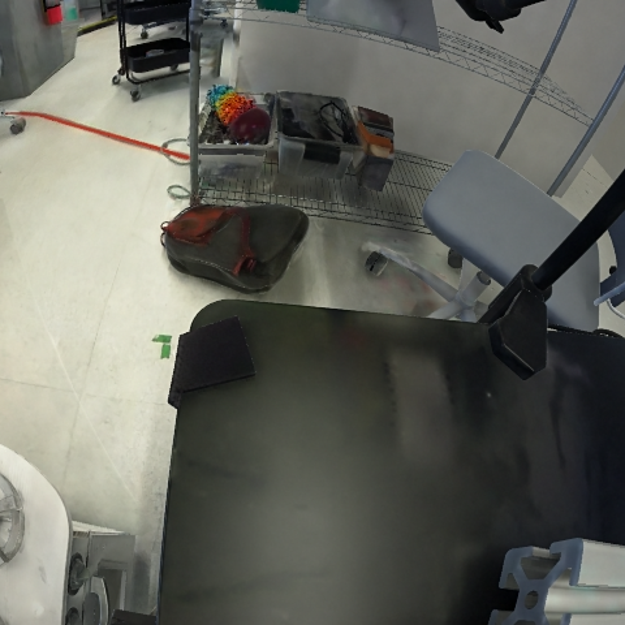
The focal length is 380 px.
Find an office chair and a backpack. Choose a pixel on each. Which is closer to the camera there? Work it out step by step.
Office chair: at (495, 236), depth: about 65.6 cm
Backpack: at (241, 236), depth: about 98.2 cm
Comparison: 65.6 < 98.2
Closer to the camera: office chair
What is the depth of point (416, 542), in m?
0.111
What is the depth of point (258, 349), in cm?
14.9
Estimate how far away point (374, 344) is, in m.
0.156
